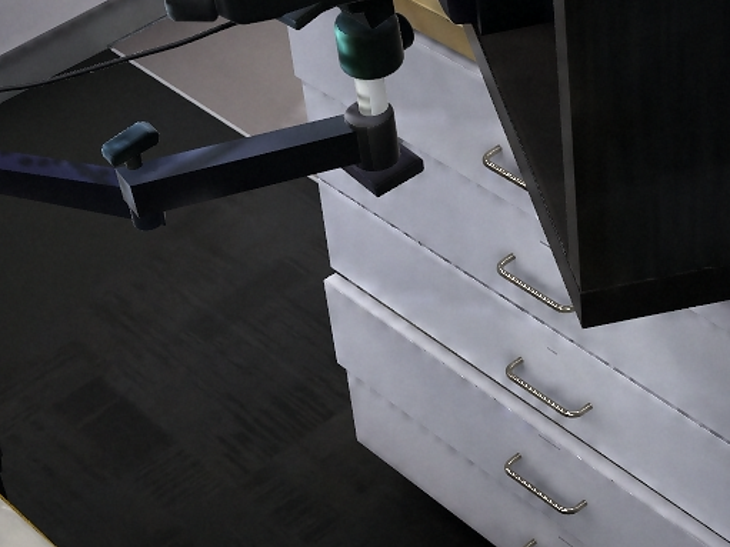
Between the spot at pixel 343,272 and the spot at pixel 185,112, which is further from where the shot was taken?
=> The spot at pixel 185,112.
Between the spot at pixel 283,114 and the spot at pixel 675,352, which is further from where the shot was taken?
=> The spot at pixel 283,114.
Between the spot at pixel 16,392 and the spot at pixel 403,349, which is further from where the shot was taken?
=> The spot at pixel 16,392.
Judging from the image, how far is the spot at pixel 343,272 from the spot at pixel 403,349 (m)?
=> About 0.12 m.
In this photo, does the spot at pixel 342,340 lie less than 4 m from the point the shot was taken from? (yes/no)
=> Yes.
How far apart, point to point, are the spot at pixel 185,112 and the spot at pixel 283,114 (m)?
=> About 0.17 m.
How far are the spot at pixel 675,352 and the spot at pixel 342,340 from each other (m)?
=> About 0.61 m.
